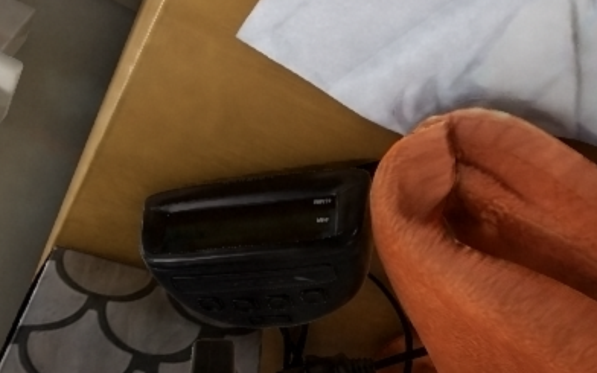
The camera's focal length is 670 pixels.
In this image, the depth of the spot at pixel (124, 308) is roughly 316 mm.
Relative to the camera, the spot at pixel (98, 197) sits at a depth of 311 mm.
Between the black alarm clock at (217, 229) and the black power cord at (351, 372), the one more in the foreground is the black alarm clock.
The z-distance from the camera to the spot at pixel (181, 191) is 298 mm.
